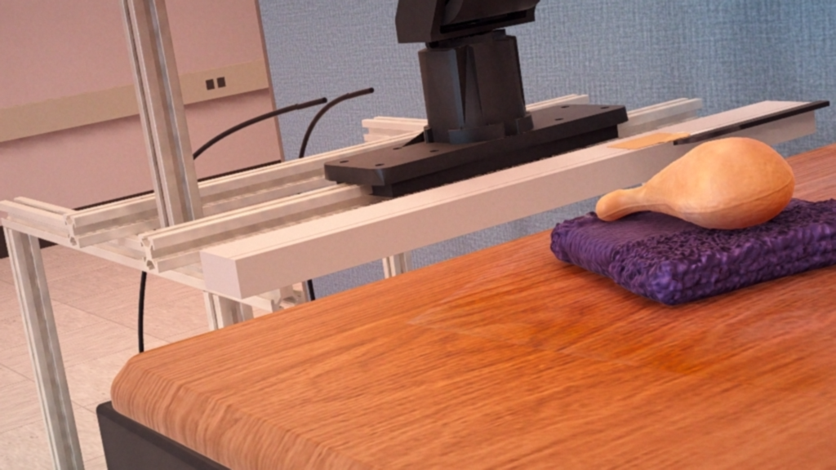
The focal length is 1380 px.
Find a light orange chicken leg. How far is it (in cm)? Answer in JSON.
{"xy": [762, 178], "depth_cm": 52.5}
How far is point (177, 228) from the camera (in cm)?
76.8
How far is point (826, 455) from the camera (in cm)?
35.8
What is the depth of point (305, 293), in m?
1.906
